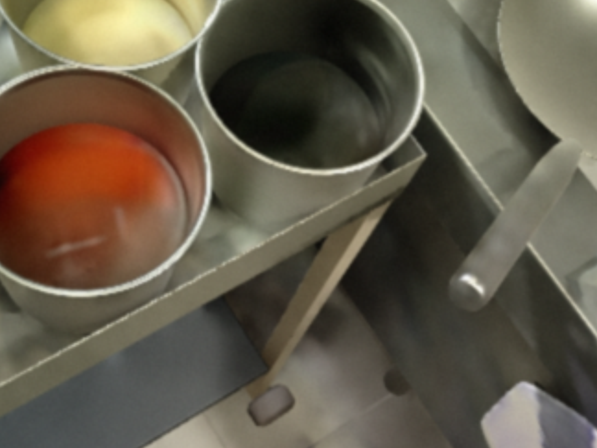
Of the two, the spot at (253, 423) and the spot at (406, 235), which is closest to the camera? The spot at (406, 235)
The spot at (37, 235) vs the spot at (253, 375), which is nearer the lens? The spot at (37, 235)
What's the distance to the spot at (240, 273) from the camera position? 70.9 centimeters
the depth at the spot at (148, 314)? 65.6 centimeters
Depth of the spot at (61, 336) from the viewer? 68.2 centimeters
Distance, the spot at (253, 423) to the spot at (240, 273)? 76.9 centimeters
